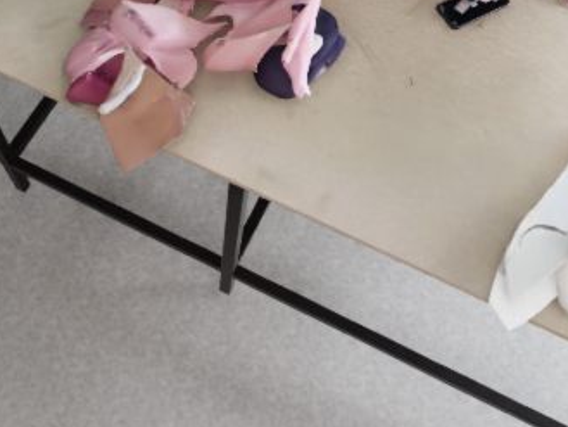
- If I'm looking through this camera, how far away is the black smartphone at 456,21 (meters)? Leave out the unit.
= 1.69
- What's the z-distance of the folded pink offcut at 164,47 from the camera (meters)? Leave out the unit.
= 1.52
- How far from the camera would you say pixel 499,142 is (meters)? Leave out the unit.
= 1.59
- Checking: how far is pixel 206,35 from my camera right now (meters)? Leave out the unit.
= 1.55
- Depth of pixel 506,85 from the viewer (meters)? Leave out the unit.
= 1.65
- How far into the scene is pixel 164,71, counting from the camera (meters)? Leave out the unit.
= 1.51
